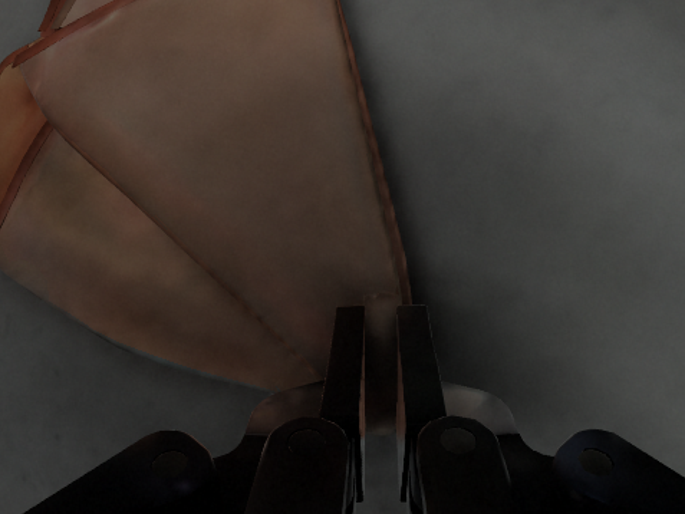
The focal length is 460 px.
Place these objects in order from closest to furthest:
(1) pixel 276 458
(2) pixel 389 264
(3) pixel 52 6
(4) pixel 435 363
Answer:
(1) pixel 276 458 < (4) pixel 435 363 < (2) pixel 389 264 < (3) pixel 52 6

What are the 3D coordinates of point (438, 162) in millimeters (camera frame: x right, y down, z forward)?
(24, -24, 116)

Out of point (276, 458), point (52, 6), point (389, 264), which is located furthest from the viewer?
point (52, 6)

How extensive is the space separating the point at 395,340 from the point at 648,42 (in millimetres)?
122

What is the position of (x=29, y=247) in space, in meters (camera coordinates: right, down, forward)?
(-0.096, -0.004, 0.121)

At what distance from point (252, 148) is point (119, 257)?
0.153 feet

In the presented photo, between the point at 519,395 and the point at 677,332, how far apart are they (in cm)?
5.1

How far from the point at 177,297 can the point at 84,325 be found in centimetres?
3.3

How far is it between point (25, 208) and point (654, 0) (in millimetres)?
213

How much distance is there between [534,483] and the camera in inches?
2.22

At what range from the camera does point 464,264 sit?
0.370ft

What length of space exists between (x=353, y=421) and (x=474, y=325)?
0.05 meters

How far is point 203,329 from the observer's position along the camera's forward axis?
0.370 ft

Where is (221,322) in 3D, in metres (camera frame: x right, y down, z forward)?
(-0.030, 0.016, 0.112)

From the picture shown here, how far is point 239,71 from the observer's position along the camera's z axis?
0.379 ft

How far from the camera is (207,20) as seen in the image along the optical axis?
0.389ft

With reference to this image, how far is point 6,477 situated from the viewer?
0.12 meters

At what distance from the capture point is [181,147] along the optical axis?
0.381 ft

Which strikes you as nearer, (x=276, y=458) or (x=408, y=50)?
(x=276, y=458)

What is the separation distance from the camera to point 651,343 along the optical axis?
10.5 cm

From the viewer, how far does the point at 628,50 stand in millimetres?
113

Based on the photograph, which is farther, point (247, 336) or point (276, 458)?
point (247, 336)

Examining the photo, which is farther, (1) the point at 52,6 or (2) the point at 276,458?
(1) the point at 52,6
